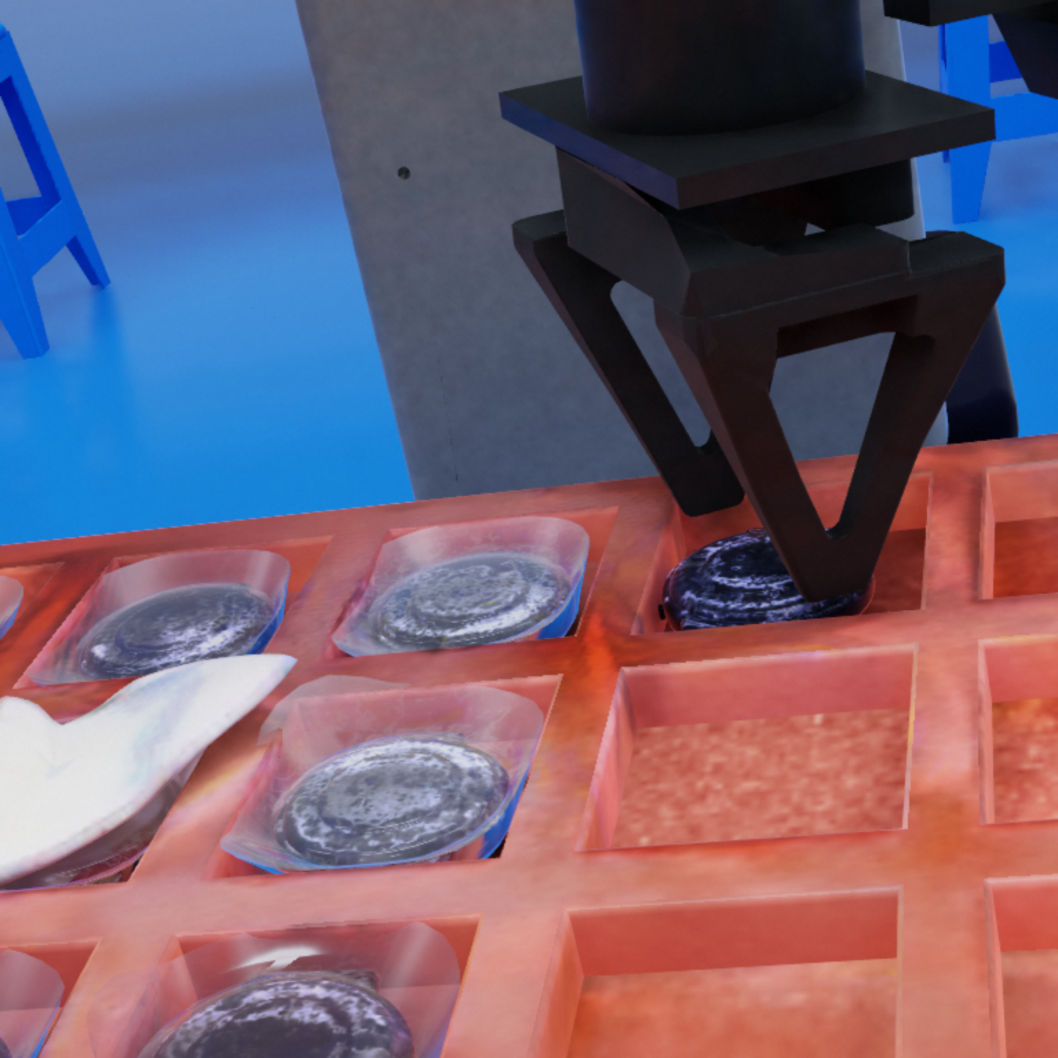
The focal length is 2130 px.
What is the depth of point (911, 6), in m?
0.439
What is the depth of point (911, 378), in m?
0.425
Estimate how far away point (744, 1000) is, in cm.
35.8
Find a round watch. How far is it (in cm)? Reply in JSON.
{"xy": [492, 558], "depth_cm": 49.9}
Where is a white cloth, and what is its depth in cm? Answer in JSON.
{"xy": [197, 701], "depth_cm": 43.1}
